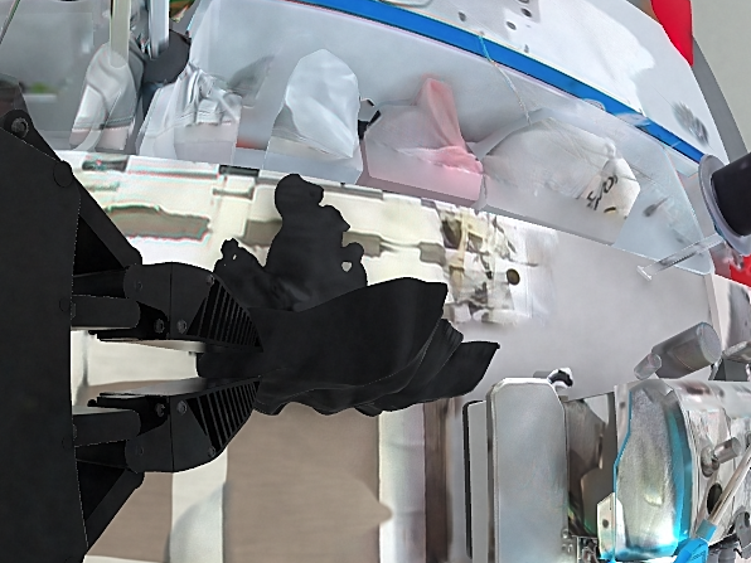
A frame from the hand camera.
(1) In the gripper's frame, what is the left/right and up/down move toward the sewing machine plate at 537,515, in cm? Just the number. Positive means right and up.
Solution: 14.9, -13.4
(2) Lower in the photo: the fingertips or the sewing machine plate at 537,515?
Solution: the sewing machine plate at 537,515
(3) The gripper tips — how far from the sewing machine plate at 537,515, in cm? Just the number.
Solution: 30.2
